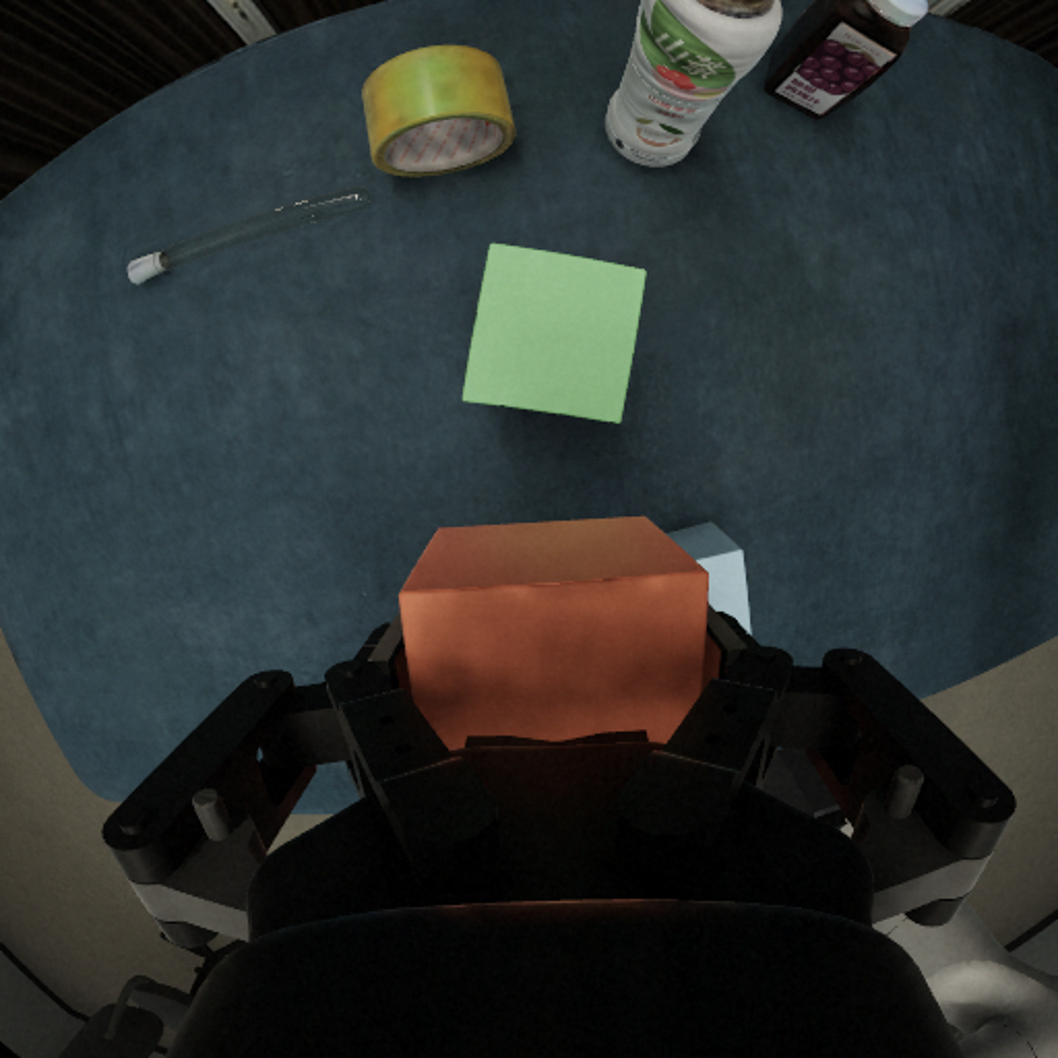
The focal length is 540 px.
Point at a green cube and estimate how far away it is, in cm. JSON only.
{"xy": [532, 348], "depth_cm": 22.0}
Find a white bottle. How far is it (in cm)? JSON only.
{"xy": [670, 112], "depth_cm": 23.5}
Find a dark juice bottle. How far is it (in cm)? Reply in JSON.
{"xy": [856, 34], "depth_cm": 18.5}
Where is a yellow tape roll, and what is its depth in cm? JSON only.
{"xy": [418, 122], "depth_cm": 23.6}
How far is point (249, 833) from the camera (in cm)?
6.9
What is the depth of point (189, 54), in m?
0.411
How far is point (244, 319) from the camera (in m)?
0.342
